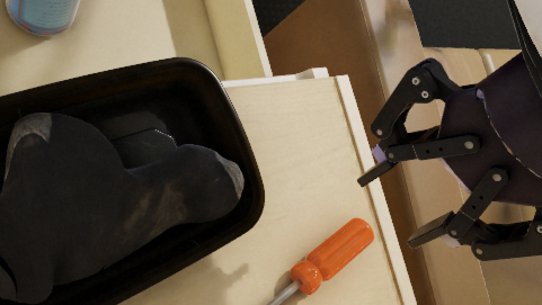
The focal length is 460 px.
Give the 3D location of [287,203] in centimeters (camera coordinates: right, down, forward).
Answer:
(1.6, 4.8, 43.5)

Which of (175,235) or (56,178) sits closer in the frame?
(56,178)

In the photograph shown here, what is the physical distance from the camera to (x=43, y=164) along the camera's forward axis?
0.845ft

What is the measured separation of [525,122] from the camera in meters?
0.227

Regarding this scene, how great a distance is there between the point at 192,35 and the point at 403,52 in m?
0.295

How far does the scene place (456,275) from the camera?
58.8 centimetres

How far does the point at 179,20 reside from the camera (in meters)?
0.636

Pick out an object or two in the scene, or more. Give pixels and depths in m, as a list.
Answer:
- screwdriver [351,236]: 0.422 m
- black sock [72,224]: 0.256 m

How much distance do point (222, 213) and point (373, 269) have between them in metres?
0.203

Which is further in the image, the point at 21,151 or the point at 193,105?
the point at 193,105

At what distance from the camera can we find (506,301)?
2.546 feet

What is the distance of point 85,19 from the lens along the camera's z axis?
0.566 meters

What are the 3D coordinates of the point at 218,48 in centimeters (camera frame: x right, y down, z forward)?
(-7.6, -14.9, 65.6)

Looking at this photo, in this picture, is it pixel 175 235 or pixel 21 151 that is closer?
pixel 21 151

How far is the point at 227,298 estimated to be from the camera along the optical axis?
38.2 centimetres

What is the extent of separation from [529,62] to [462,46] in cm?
193.5

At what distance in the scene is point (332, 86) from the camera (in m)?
0.502

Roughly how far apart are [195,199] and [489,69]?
1.100 metres
